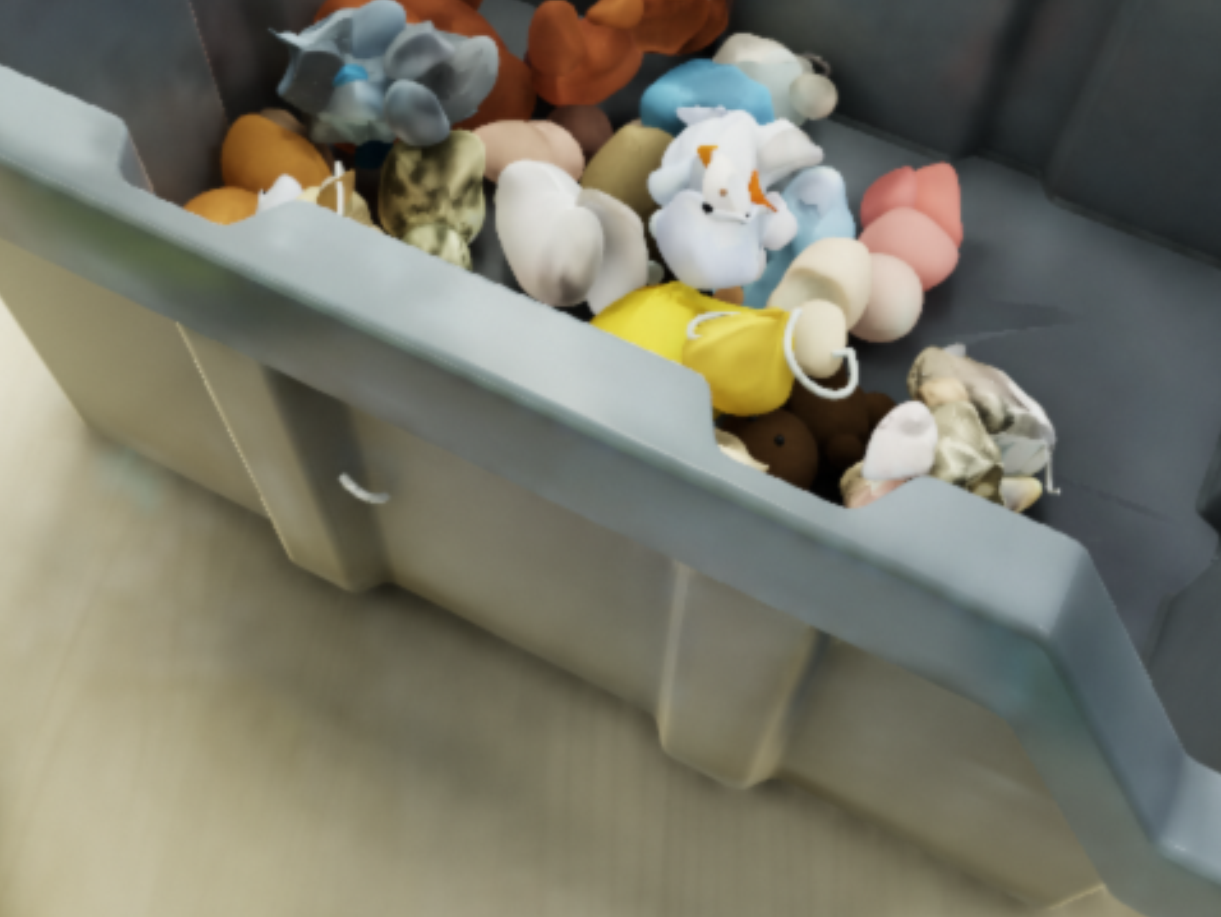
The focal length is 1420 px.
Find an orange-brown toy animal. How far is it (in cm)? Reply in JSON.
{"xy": [673, 14], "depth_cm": 44.1}
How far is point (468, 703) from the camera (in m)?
0.386
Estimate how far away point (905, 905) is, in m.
0.360
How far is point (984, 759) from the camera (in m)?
0.299
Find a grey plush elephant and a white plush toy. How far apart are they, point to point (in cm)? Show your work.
Grey plush elephant: at (341, 100), depth: about 41.0 cm
White plush toy: at (542, 246), depth: about 41.5 cm
Offset across the image: about 7.1 cm
Depth offset = 41.5 - 41.0 = 0.5 cm
Distance = sqrt(offset across the image^2 + depth offset^2) = sqrt(7.1^2 + 0.5^2) = 7.1 cm
